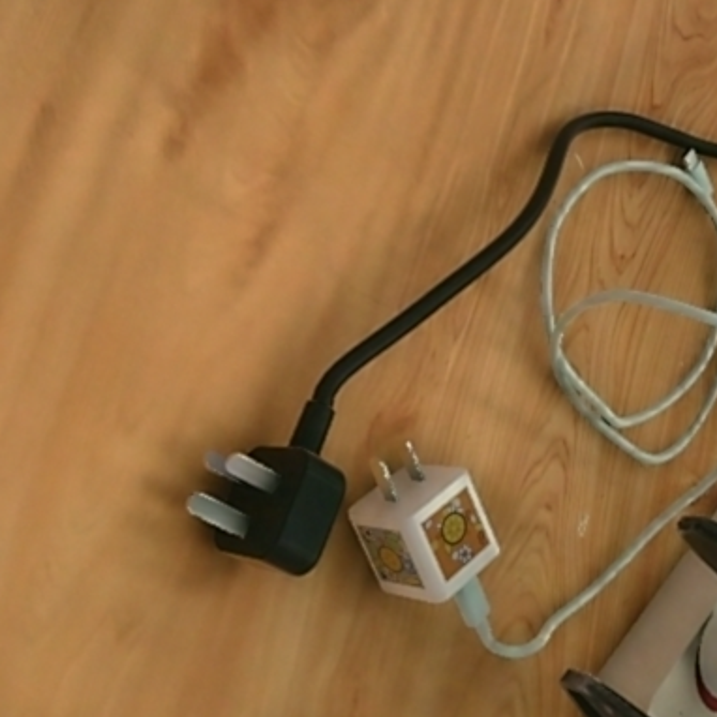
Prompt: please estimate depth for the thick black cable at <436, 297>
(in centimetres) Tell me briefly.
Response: Its depth is about 32.7 cm.

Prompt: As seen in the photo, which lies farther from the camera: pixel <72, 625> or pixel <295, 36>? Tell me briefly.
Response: Pixel <295, 36>, by depth.

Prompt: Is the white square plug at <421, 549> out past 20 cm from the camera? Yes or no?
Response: yes

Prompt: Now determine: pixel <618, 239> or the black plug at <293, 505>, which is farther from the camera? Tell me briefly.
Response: I'd go with pixel <618, 239>.

